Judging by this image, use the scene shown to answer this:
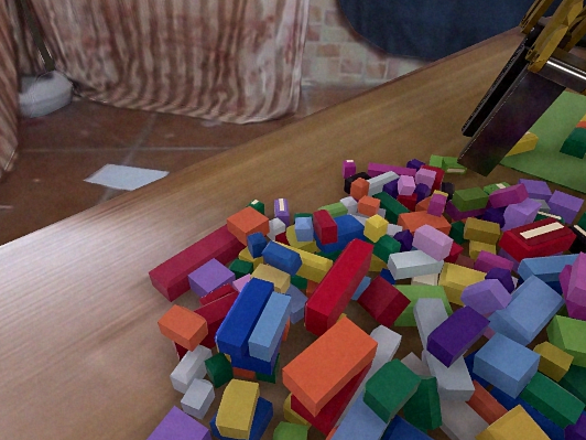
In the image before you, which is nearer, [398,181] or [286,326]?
[286,326]

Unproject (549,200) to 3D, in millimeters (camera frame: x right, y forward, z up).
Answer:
(161, 243, 13)

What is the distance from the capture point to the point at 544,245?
191 mm

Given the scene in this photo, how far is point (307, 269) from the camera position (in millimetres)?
185

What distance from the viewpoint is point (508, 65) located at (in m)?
0.257

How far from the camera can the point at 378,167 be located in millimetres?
270

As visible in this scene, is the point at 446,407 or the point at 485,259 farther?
the point at 485,259

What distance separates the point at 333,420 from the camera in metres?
0.130

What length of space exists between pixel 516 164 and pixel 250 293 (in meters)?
0.233

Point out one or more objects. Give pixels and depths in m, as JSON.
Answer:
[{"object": "magenta brick", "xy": [521, 193], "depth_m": 0.209}, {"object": "purple brick", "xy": [463, 328], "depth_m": 0.147}, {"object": "red brick", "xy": [180, 265], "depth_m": 0.190}]

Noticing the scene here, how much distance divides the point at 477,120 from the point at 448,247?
0.138 meters

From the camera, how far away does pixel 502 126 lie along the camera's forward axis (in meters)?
0.232

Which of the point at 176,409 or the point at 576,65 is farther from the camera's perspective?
the point at 576,65

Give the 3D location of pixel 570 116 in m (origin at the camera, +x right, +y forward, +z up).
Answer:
(0.252, 0.350, 0.094)

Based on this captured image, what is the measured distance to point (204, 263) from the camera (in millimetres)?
194

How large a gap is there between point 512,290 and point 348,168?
5.08 inches

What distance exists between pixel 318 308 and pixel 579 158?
10.26 inches

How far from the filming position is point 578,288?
0.155 m
